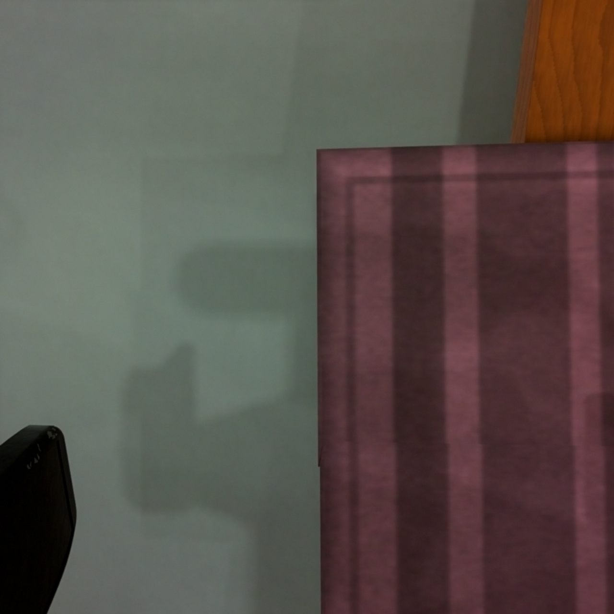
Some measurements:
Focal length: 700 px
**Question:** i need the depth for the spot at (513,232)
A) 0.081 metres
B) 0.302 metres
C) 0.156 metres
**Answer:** C

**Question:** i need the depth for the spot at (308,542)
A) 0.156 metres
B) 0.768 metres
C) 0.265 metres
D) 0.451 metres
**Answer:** C

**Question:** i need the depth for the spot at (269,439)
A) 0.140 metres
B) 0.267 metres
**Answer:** B

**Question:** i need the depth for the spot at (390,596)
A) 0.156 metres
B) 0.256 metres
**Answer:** A

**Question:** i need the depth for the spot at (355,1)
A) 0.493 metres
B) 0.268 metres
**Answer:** B

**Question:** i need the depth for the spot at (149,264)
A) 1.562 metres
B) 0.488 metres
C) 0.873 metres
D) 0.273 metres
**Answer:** D

